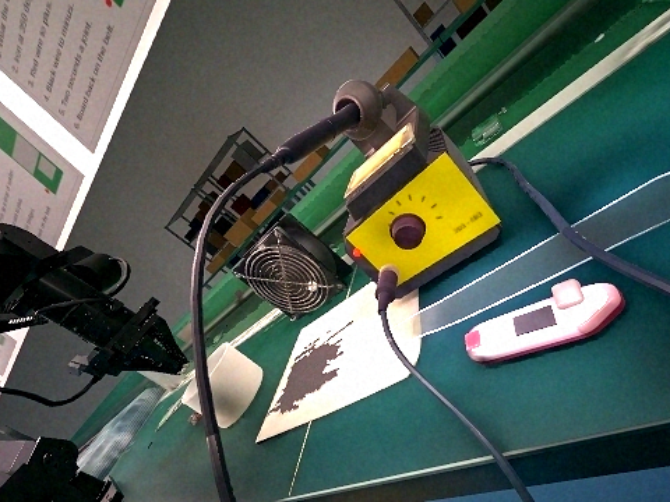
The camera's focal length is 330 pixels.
At what distance from the camera does the black soldering iron cord located at (200, 261) appear?
Along the camera's viewing axis, the black soldering iron cord located at (200, 261) is 148 millimeters out.
Depth order question: does the white sheet located at (324, 375) come after the soldering station located at (430, 216) going away from the camera? (yes/no)
Yes.
Out of point (140, 343) and the soldering iron holder located at (376, 133), which is closer in?
In this photo, of point (140, 343) and the soldering iron holder located at (376, 133), the one closer to the camera is the soldering iron holder located at (376, 133).
What is the depth value of point (229, 193)?
Point (229, 193) appears at a camera distance of 170 millimeters.
I need to know which of the black fan located at (263, 271) and point (458, 177) is farther from the camera.
Of the pair the black fan located at (263, 271) and point (458, 177), the one farther out is the black fan located at (263, 271).
what depth is point (543, 456) at
Point (543, 456) lies at roughly 140 millimeters from the camera.
depth from camera for point (56, 57)
Point (56, 57) is at a depth of 440 millimeters.
Who is nearer to the camera, point (542, 287) or point (628, 92)?
Comparing how far point (542, 287) and point (628, 92) are from the camera, the nearer is point (542, 287).
